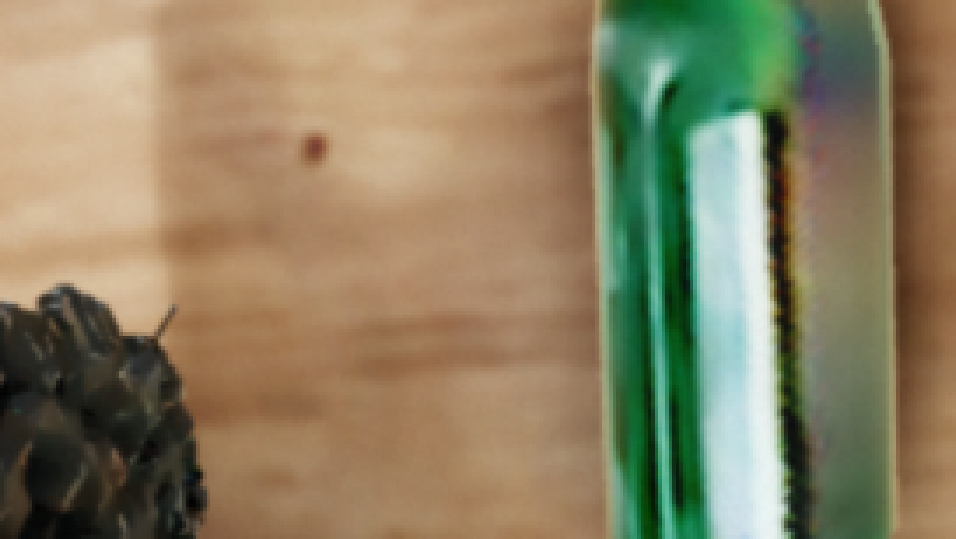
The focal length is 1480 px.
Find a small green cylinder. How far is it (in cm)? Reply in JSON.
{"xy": [768, 393], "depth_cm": 12.6}
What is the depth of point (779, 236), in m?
0.125
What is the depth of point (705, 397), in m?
0.127
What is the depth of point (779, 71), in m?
0.123
